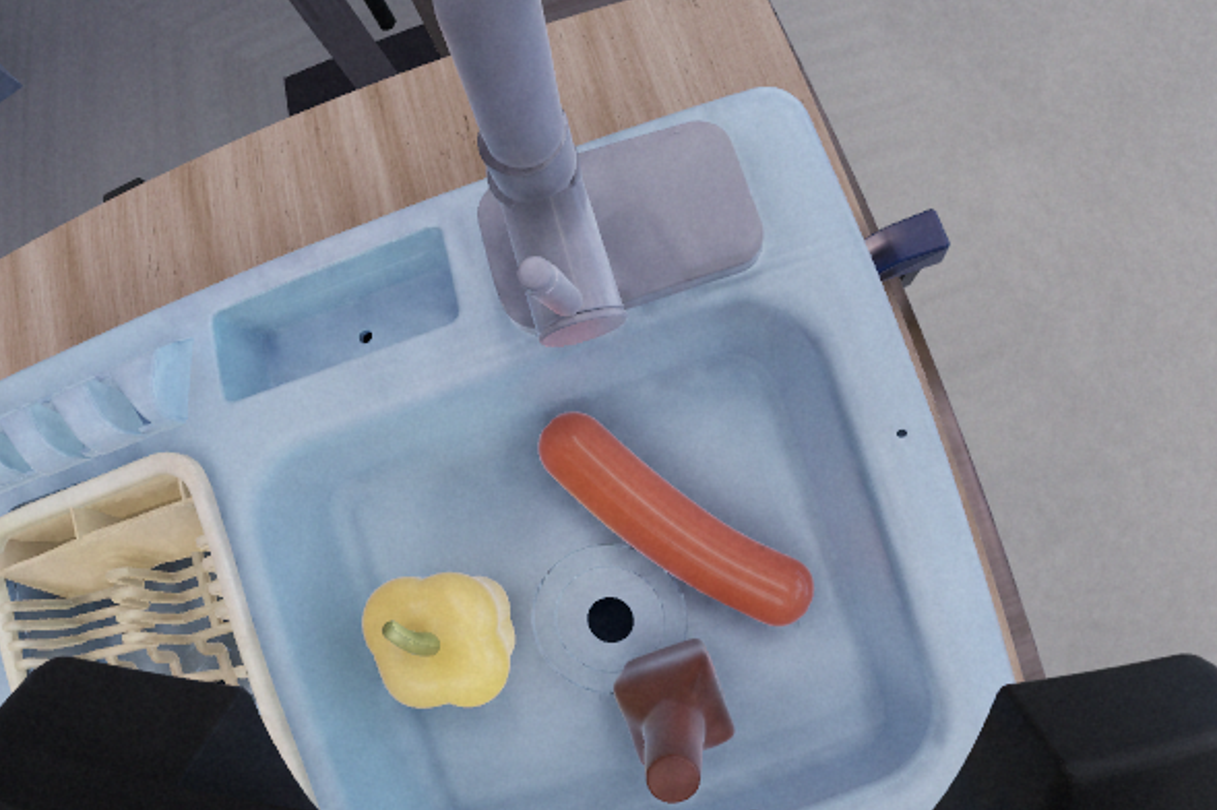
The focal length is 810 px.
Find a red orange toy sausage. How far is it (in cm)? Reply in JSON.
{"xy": [732, 561], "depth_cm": 27.4}
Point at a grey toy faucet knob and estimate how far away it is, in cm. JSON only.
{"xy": [587, 325], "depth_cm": 21.2}
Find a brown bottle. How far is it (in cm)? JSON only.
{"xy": [664, 715], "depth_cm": 22.1}
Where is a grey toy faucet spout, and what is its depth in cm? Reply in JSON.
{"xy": [525, 116], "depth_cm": 17.1}
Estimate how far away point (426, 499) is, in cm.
30.4
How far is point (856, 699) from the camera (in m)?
0.290
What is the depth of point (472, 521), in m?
0.303
